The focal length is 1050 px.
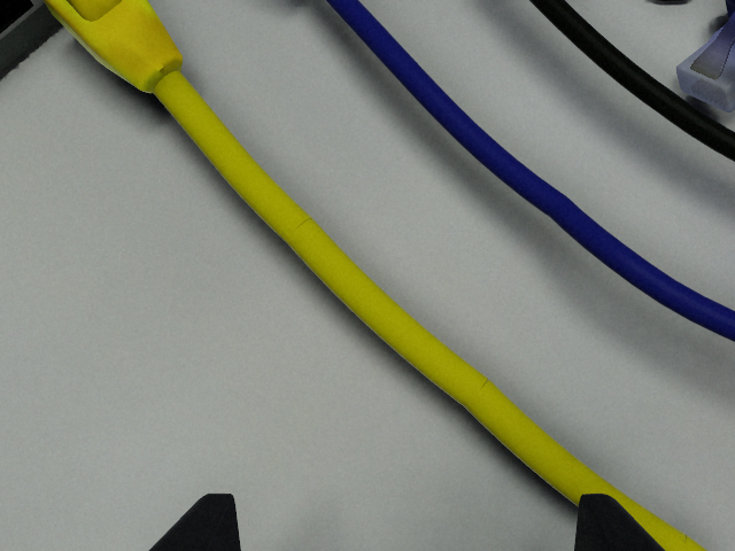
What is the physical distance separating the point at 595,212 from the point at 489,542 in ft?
0.189

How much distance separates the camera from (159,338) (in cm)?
17.5

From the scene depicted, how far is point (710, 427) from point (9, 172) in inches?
4.93

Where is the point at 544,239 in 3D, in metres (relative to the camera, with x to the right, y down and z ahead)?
(0.030, -0.006, 0.177)

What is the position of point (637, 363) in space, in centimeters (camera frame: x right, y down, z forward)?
(4.4, 1.4, 17.2)

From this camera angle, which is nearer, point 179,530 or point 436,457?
point 179,530

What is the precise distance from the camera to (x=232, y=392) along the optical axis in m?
0.172

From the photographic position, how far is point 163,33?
0.169m

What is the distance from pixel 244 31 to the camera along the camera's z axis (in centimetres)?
18.8

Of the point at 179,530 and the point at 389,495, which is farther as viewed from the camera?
the point at 389,495

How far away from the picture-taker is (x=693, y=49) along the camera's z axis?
0.185 m

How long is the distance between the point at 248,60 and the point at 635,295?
3.10 inches

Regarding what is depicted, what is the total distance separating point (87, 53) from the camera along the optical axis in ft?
0.616

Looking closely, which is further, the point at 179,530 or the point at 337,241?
the point at 337,241

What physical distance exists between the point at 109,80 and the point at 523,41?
74 millimetres

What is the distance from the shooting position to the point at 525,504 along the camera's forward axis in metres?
0.166

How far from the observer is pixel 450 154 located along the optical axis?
0.181 m
